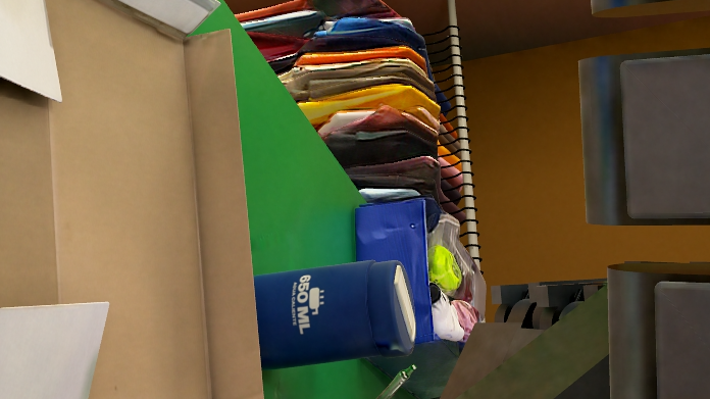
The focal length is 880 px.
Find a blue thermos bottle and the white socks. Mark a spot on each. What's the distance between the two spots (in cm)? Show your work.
Blue thermos bottle: at (296, 332), depth: about 75.6 cm
White socks: at (454, 323), depth: about 116.0 cm
Offset across the image: about 18.8 cm
Depth offset = 116.0 - 75.6 = 40.4 cm
Straight-line distance = sqrt(offset across the image^2 + depth offset^2) = sqrt(18.8^2 + 40.4^2) = 44.6 cm
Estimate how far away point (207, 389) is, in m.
0.694
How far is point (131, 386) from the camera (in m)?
0.589
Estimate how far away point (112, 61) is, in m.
0.639
